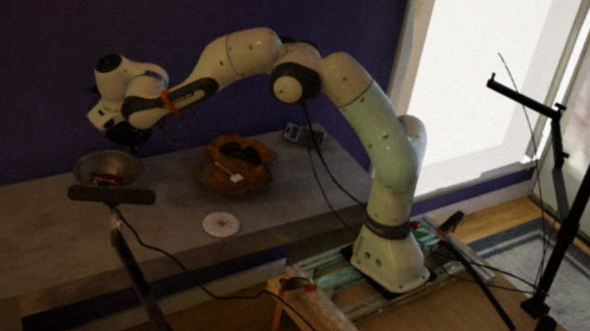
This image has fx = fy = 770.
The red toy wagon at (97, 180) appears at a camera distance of 7.3 ft.
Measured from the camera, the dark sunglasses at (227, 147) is 8.1 ft away.
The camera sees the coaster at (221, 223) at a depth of 7.3 ft.
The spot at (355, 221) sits 8.0 ft from the camera.
